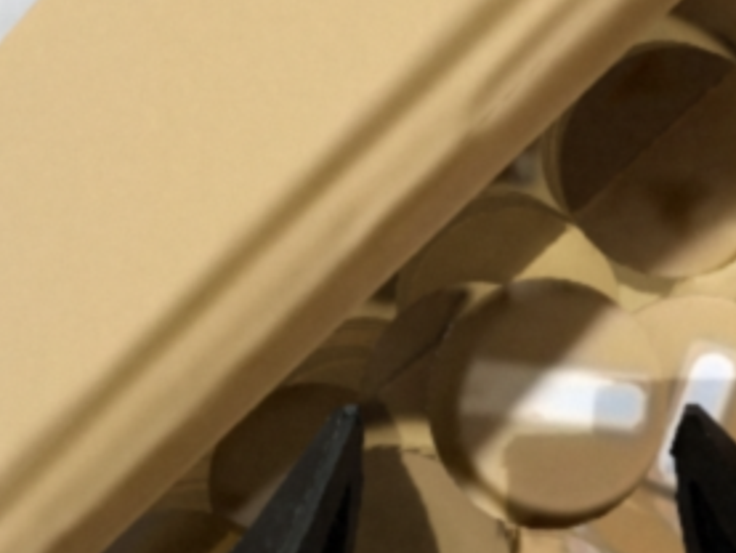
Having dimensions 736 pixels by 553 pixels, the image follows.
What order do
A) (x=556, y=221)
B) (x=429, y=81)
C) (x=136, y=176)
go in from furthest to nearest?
(x=556, y=221) > (x=136, y=176) > (x=429, y=81)

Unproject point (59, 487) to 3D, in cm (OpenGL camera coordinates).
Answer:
(-4.3, -3.0, -9.3)

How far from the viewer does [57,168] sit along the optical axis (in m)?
0.099

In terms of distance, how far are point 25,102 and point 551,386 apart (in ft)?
0.390

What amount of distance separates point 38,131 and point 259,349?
0.196 feet

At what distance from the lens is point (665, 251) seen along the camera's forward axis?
4.16 inches

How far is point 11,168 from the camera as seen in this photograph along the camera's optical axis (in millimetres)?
105

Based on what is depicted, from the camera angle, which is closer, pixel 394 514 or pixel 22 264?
pixel 22 264

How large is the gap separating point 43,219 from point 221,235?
0.038 meters

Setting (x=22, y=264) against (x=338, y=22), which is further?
(x=22, y=264)

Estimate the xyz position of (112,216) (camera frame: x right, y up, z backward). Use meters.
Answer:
(-0.038, 0.011, -0.091)

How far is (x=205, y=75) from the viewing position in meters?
0.086

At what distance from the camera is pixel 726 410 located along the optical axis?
10.8 centimetres

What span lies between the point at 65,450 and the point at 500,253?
87mm

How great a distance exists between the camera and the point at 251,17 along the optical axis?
0.083 meters

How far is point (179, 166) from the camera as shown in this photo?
3.37 inches

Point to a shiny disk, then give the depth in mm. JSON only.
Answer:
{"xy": [538, 402], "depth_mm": 112}

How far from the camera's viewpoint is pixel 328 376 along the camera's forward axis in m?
0.137
